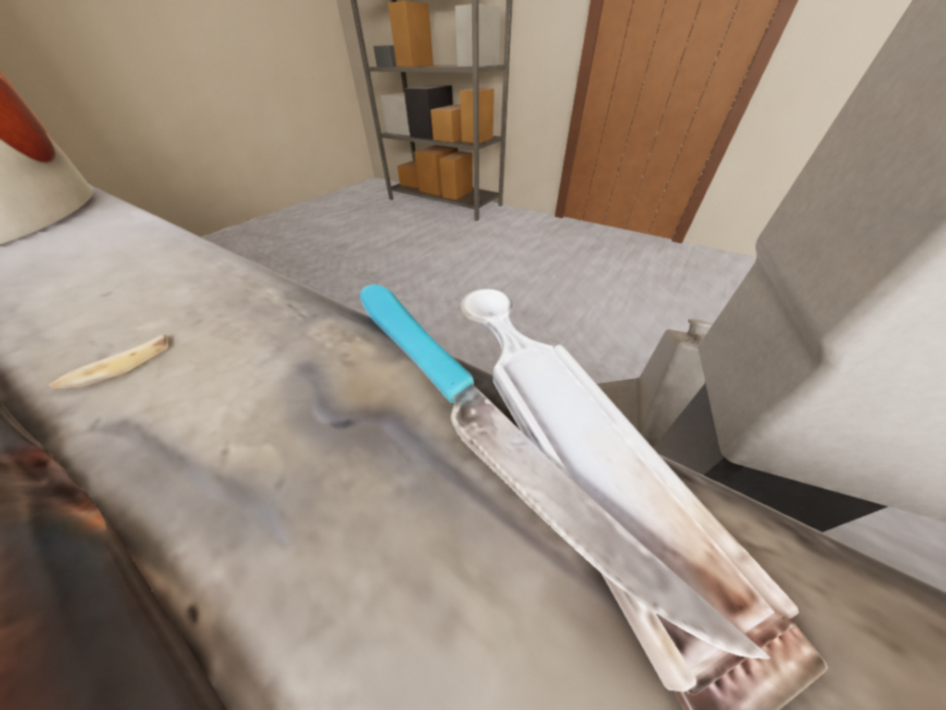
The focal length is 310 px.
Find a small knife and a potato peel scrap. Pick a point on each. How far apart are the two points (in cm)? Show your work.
Small knife: at (630, 557), depth ≈ 7.9 cm
Potato peel scrap: at (83, 375), depth ≈ 14.3 cm
Difference in the image plane ≈ 22.5 cm
Depth difference = 14.3 − 7.9 = 6.4 cm
Straight-line distance = √(difference in the image plane² + depth difference²) = √(22.5² + 6.4²) = 23.4 cm
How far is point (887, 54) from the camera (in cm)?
18.2
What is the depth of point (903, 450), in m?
0.198
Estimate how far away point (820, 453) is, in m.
0.221
